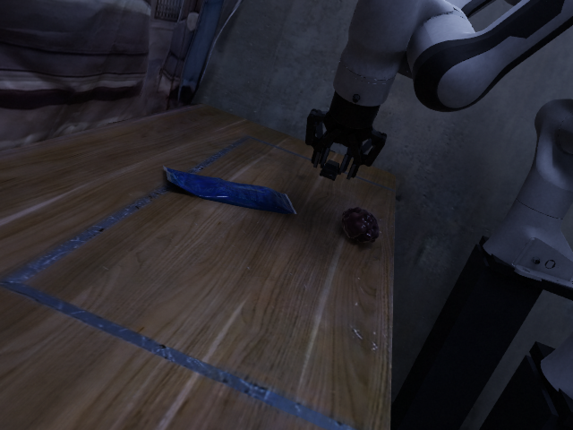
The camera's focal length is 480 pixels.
**What is the depth value of the purple toy grapes located at (361, 227)? [centimetres] Roughly is fine. Spell it out.**
ninety-six centimetres

**Identify whichever of the surface at (265, 136) and the surface at (143, 343) lies farther from the camera.**
the surface at (265, 136)

**camera distance: the surface at (439, 141) less than the surface at (217, 283)? Return a boolean.**
false

**how far between the surface at (418, 106) and the purple toy grapes located at (361, 227)
[centimetres] Roughly is fine. Spell it out.**
eighty centimetres

